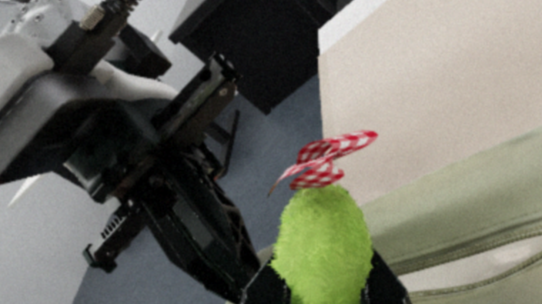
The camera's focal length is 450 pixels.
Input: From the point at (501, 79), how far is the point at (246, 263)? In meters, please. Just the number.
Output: 0.292
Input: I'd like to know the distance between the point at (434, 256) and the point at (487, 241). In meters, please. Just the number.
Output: 0.019
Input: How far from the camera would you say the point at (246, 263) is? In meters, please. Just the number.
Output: 0.199
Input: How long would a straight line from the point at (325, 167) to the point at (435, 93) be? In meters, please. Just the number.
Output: 0.365
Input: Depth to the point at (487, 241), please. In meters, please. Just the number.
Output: 0.132
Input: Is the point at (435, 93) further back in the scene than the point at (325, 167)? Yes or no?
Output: Yes.
